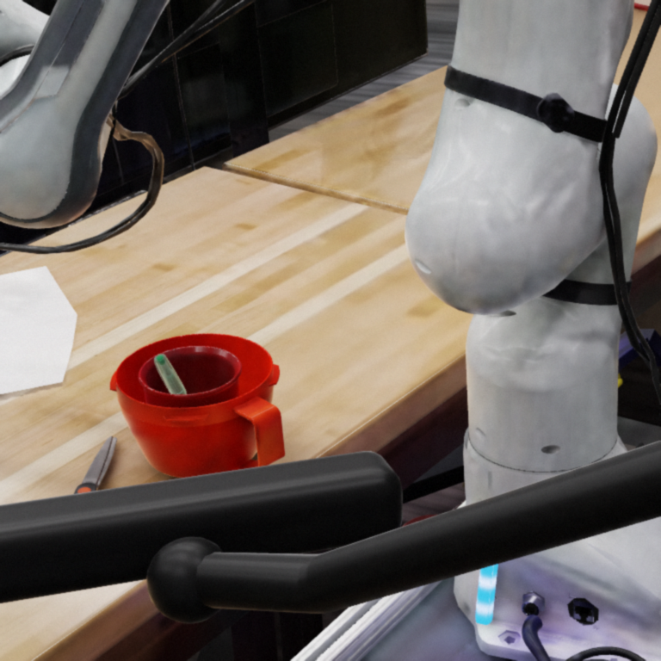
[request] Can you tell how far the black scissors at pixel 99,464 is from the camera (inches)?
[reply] Its depth is about 48.4 in.
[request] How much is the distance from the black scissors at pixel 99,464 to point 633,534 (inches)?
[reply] Roughly 18.3 in.
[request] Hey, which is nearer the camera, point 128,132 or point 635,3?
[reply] I'd say point 128,132.
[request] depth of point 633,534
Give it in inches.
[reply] 40.3 in.
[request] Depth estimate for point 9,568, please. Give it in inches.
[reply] Its depth is about 19.9 in.
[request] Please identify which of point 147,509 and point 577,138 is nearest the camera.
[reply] Looks like point 147,509.
